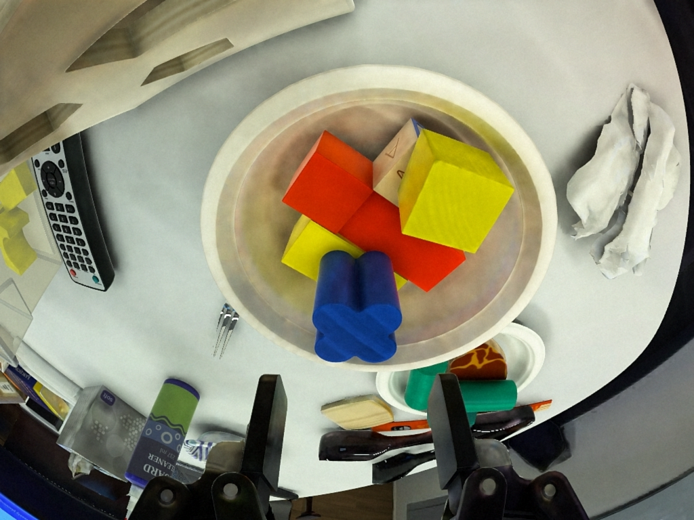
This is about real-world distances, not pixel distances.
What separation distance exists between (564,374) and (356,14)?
367mm

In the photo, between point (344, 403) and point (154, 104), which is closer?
point (154, 104)

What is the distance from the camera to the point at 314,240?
5.87 inches

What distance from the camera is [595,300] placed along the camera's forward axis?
0.21 meters

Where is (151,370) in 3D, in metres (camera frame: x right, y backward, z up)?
(-0.244, -0.330, -0.138)

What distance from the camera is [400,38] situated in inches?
4.92

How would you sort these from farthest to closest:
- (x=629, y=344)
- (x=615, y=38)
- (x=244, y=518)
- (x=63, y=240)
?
(x=629, y=344) > (x=63, y=240) > (x=615, y=38) > (x=244, y=518)

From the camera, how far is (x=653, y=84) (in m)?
0.11

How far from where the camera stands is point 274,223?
0.571 feet

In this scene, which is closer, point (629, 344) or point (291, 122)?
point (291, 122)

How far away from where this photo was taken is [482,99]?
0.285ft

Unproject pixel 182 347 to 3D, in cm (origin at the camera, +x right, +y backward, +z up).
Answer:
(-16.6, -28.6, -8.8)

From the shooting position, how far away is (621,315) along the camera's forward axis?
220mm

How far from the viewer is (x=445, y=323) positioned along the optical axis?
0.17 meters

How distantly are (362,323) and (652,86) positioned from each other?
8.81 inches

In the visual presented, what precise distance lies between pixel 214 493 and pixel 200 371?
0.29 metres

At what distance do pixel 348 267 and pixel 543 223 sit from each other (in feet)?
0.28
